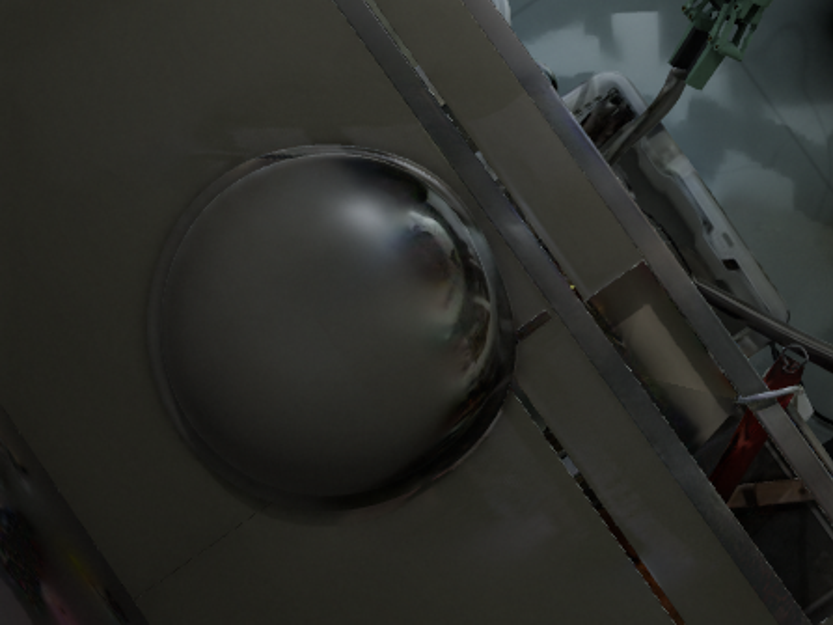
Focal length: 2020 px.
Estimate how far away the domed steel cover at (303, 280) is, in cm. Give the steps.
True size: about 35.9 cm
Endpoints: (245, 162), (409, 492)
Size in pixels = sqrt((409 - 245)^2 + (492 - 162)^2) = 369 px
Depth = focal length * true size / size in pixels = 2020 * 35.9 / 369 = 196.5 cm
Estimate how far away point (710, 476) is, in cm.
214.0
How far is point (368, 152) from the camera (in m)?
1.97
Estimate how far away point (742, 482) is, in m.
2.23
